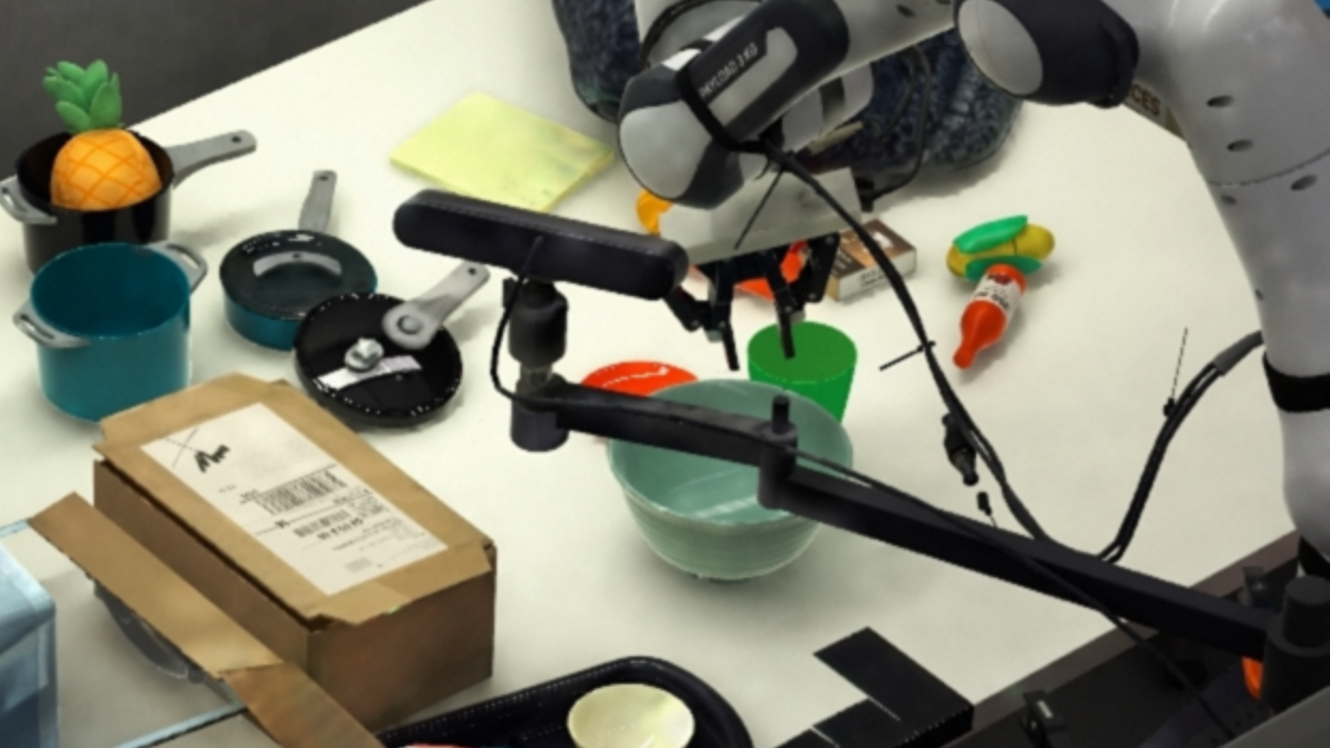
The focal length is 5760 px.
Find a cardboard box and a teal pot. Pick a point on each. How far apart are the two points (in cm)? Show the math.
Cardboard box: at (233, 510), depth ≈ 379.1 cm
Teal pot: at (116, 356), depth ≈ 403.1 cm
Offset in the image plane ≈ 13.7 cm
Depth offset = 403.1 - 379.1 = 24.0 cm
Total distance = sqrt(offset in the image plane^2 + depth offset^2) = sqrt(13.7^2 + 24.0^2) = 27.6 cm
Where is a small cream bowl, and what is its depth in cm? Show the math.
Pixel: (631, 736)
Opposite edges: (571, 734), (692, 734)
Span in the image = 692 - 571 = 121 px
True span ≈ 7.9 cm
Depth = focal length * true span / span in the image = 5760 * 7.9 / 121 = 376.1 cm
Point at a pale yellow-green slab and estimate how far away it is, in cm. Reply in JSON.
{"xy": [467, 163], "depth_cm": 434.4}
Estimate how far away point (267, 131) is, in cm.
439.1
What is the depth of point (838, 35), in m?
3.566
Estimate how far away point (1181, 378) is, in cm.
414.8
